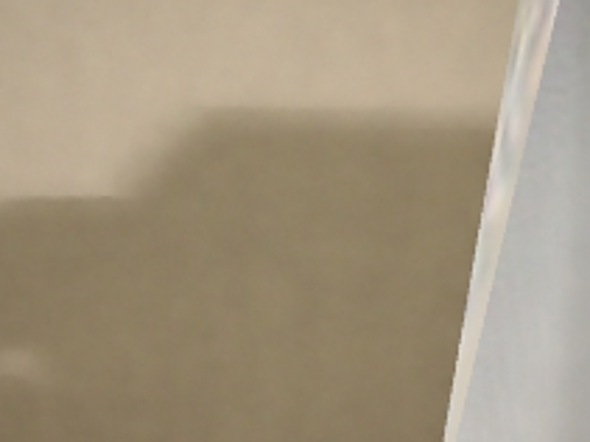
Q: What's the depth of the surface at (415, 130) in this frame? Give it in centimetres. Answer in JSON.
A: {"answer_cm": 7.9}
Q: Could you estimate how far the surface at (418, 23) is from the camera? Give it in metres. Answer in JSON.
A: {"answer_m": 0.074}
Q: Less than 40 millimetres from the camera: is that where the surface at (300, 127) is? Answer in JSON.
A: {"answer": false}
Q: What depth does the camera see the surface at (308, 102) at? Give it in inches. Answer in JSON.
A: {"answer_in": 3.0}
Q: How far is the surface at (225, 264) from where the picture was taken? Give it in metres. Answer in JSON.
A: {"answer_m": 0.086}
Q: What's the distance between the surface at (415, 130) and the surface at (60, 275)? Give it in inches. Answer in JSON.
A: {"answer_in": 1.2}
